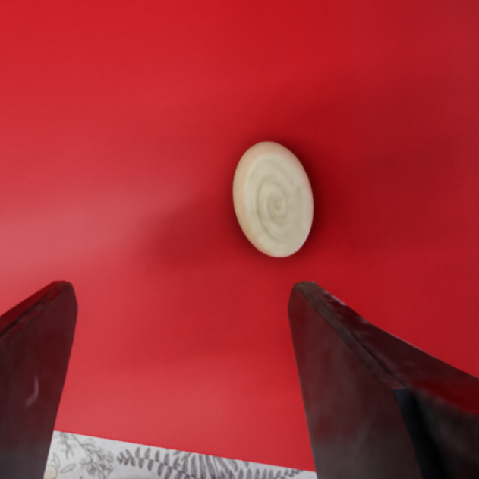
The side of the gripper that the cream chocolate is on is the right.
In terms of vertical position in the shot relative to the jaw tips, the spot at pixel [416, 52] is further up.
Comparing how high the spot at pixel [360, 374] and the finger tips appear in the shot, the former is lower.
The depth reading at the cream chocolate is 17.0 centimeters.
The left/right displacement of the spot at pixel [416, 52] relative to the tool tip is 7.7 centimeters right.
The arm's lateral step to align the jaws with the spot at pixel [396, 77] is 7.1 centimeters right.
